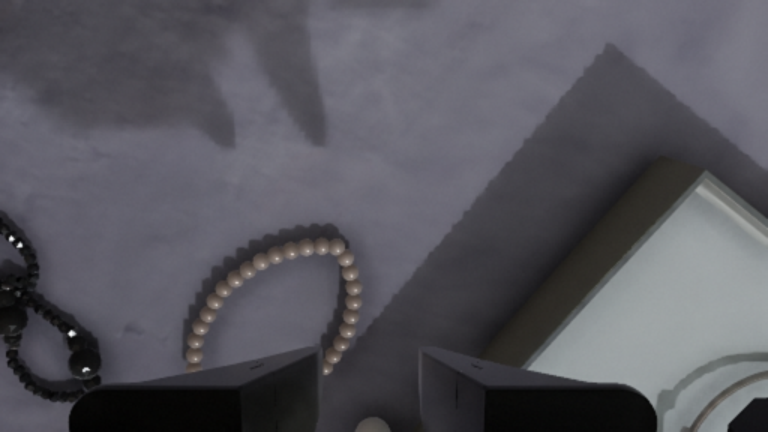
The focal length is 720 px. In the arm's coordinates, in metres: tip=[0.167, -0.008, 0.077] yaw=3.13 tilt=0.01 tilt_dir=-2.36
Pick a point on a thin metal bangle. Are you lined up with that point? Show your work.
Thin metal bangle: pixel (723, 395)
Where the gripper would land: (372, 285)
Gap right in the picture ≈ 0.120 m
Gap up in the picture ≈ -0.037 m
Picture right, in the arm's axes = (cos(yaw), sin(yaw)) = (cos(3.13), sin(3.13)) = (-1.000, 0.012)
Picture up, in the arm's axes = (-sin(yaw), cos(yaw)) = (-0.012, -1.000)
Move = gap right · picture right + gap up · picture up = 0.120 · (-1.000, 0.012) + (-0.037) · (-0.012, -1.000) = (-0.120, 0.038) m
Target = tip + move = (0.167, -0.008) + (-0.120, 0.038) = (0.047, 0.030) m
Distance to move = √((-0.120)² + 0.038²) = 0.126 m
Lined up (within 0.02 m)? 0.126 ≥ 0.02, so no
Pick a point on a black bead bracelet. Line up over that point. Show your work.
Black bead bracelet: pixel (83, 360)
Where the gripper would land: (372, 285)
Gap right in the picture ≈ -0.099 m
Gap up in the picture ≈ -0.023 m
Picture right, in the arm's axes = (cos(yaw), sin(yaw)) = (cos(3.13), sin(3.13)) = (-1.000, 0.012)
Picture up, in the arm's axes = (-sin(yaw), cos(yaw)) = (-0.012, -1.000)
Move = gap right · picture right + gap up · picture up = -0.099 · (-1.000, 0.012) + (-0.023) · (-0.012, -1.000) = (0.099, 0.022) m
Target = tip + move = (0.167, -0.008) + (0.099, 0.022) = (0.266, 0.014) m
Distance to move = √(0.099² + 0.022²) = 0.101 m
Lined up before moving (within 0.02 m)? 0.101 ≥ 0.02, so no
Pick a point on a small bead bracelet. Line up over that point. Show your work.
Small bead bracelet: pixel (194, 339)
Where the gripper would land: (372, 285)
Gap right in the picture ≈ -0.062 m
Gap up in the picture ≈ -0.018 m
Picture right, in the arm's axes = (cos(yaw), sin(yaw)) = (cos(3.13), sin(3.13)) = (-1.000, 0.012)
Picture up, in the arm's axes = (-sin(yaw), cos(yaw)) = (-0.012, -1.000)
Move = gap right · picture right + gap up · picture up = -0.062 · (-1.000, 0.012) + (-0.018) · (-0.012, -1.000) = (0.062, 0.017) m
Target = tip + move = (0.167, -0.008) + (0.062, 0.017) = (0.229, 0.009) m
Distance to move = √(0.062² + 0.017²) = 0.064 m
Lined up before moving (within 0.02 m)? 0.064 ≥ 0.02, so no
